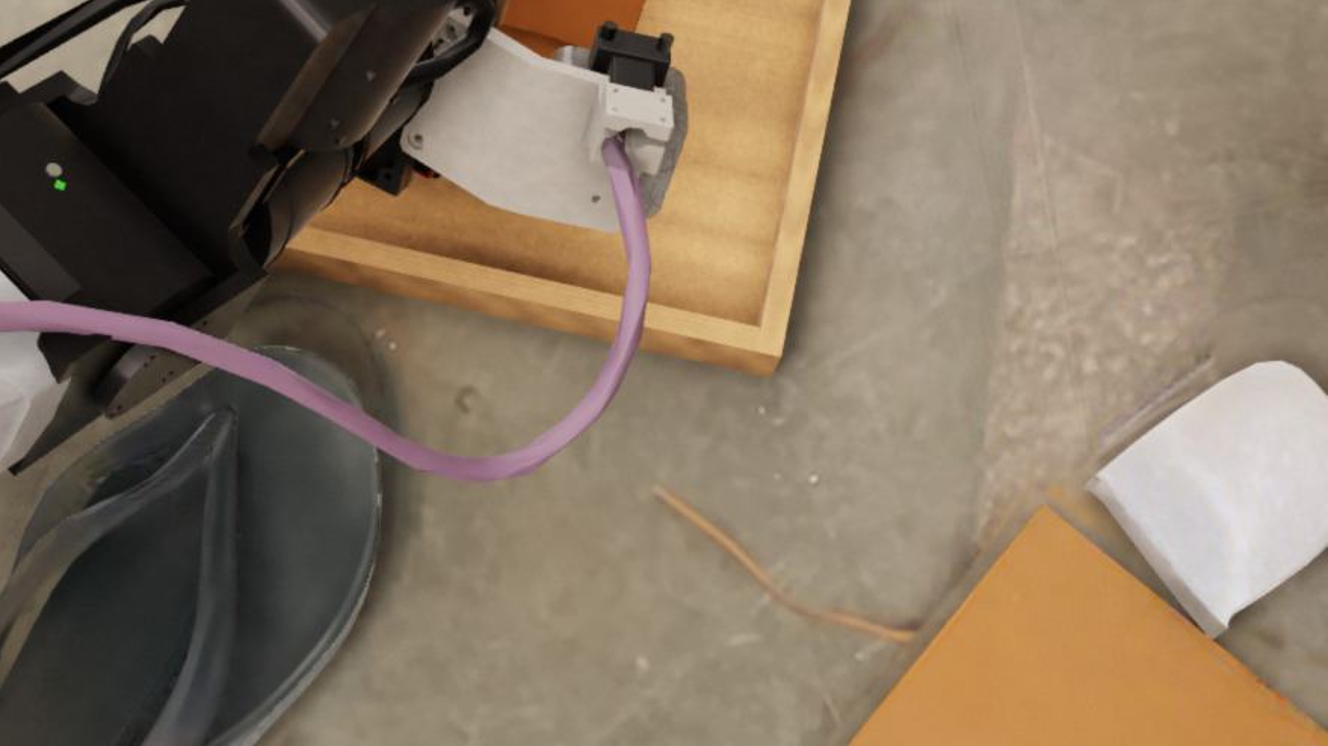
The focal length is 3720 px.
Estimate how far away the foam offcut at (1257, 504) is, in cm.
113.5
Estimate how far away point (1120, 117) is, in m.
1.218
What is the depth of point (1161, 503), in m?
1.158
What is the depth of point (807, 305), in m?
1.195
